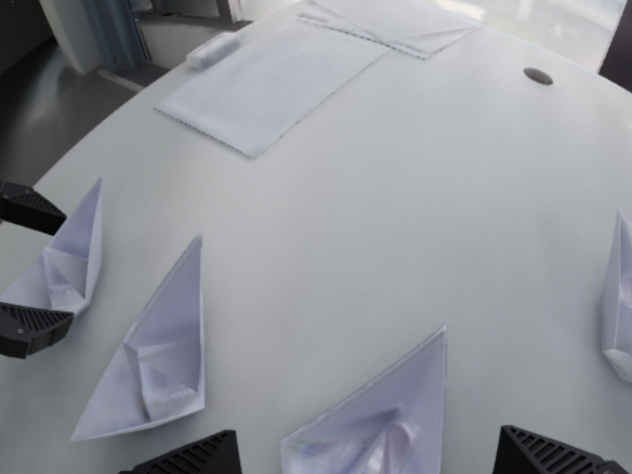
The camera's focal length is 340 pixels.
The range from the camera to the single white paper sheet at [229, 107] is 40 centimetres.
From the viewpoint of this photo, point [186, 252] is 21 centimetres away.
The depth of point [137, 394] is 21 centimetres.
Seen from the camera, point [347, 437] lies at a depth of 18 centimetres.
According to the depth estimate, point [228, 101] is 40 centimetres from the camera.
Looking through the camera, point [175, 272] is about 21 centimetres away.
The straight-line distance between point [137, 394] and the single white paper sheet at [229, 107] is 33 centimetres.
